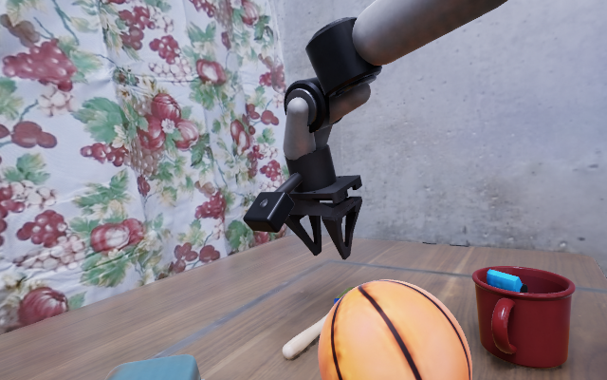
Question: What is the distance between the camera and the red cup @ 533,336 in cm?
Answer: 33 cm

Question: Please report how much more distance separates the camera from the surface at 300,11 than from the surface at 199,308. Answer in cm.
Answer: 48 cm

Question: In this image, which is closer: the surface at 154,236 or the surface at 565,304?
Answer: the surface at 565,304

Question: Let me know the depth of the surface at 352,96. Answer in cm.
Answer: 35 cm

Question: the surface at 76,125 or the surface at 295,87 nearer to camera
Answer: the surface at 295,87

